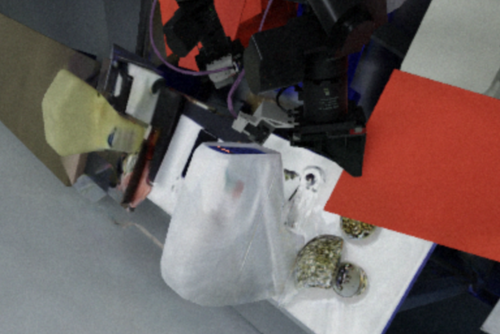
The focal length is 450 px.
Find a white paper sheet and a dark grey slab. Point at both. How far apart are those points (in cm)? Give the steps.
White paper sheet: at (163, 197), depth ≈ 154.9 cm
Dark grey slab: at (169, 112), depth ≈ 147.5 cm
Gap in the image plane ≈ 27.6 cm
Depth gap = 154.9 − 147.5 = 7.4 cm
Straight-line distance = √(gap in the image plane² + depth gap²) = √(27.6² + 7.4²) = 28.6 cm
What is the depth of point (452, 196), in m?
0.649
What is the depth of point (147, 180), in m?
1.610
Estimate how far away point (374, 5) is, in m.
0.465
